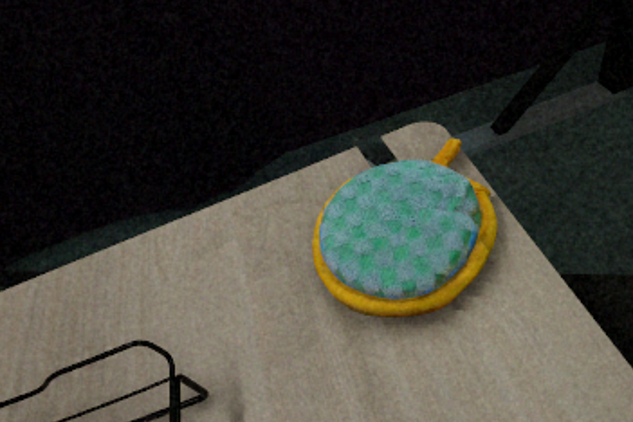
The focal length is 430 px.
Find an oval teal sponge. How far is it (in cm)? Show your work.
Location: (401, 267)
Edge pixels: (317, 271), (492, 207)
Span in pixels = sqrt((492 - 317)^2 + (271 - 207)^2) = 186 px
Real span: about 11.9 cm
Depth = focal length * real span / span in pixels = 430 * 11.9 / 186 = 27.5 cm
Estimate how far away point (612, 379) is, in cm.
21.8
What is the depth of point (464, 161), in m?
0.330
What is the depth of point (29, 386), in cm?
30.8
